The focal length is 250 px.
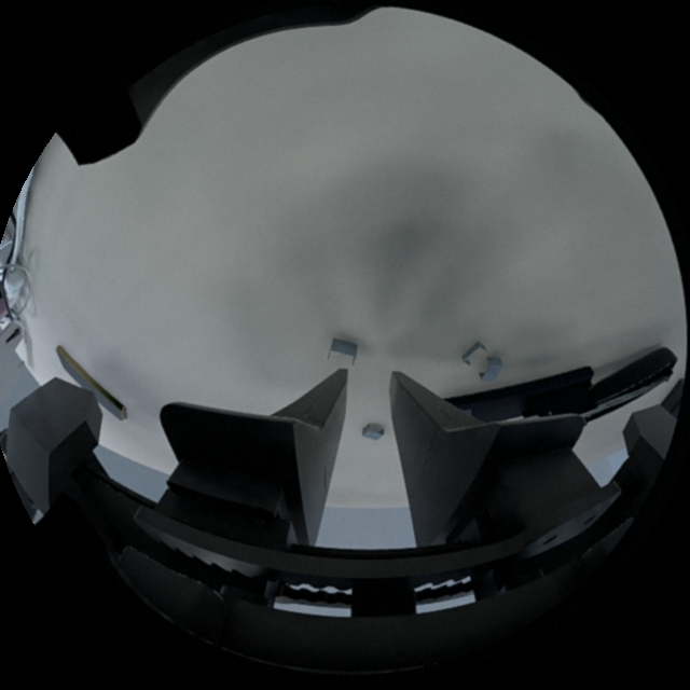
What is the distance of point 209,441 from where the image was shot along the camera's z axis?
0.038 meters

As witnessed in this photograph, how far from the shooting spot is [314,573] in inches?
0.90

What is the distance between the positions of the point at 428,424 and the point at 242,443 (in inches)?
1.91

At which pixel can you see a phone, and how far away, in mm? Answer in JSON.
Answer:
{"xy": [98, 390], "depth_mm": 226}

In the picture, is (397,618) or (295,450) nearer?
(397,618)

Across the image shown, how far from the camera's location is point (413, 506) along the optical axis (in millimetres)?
68

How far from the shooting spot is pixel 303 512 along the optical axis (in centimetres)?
4.5

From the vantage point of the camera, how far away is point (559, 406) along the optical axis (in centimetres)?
10.7

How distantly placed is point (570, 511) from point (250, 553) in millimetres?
48

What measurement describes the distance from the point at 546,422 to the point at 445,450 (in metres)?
0.025

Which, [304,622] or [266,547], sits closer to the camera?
[304,622]

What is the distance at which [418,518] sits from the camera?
6.2cm

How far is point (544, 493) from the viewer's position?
0.028 metres

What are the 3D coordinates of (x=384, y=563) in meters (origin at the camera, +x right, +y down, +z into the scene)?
(0.005, 0.030, 0.024)

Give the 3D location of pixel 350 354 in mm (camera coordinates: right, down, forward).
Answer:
(3, 4, 117)

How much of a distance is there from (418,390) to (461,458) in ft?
0.128

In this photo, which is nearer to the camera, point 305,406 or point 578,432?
point 578,432

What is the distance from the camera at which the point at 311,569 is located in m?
0.023
